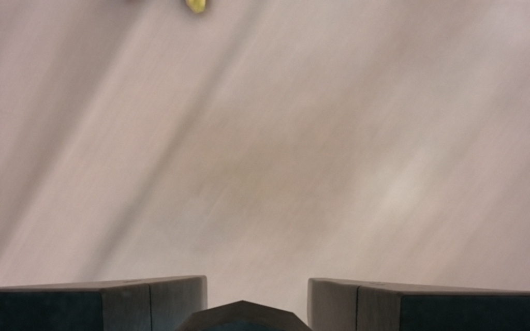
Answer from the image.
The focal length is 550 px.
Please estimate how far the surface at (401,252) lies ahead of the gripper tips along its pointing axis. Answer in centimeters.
11.4

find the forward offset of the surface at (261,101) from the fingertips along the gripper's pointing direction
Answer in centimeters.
11.8

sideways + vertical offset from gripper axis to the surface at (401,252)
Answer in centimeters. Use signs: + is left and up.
-6.8, -2.9

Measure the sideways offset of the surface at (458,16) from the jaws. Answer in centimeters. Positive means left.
-8.9

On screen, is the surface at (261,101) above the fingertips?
yes

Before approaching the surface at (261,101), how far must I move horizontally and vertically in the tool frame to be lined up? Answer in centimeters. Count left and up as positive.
-0.1, 4.4

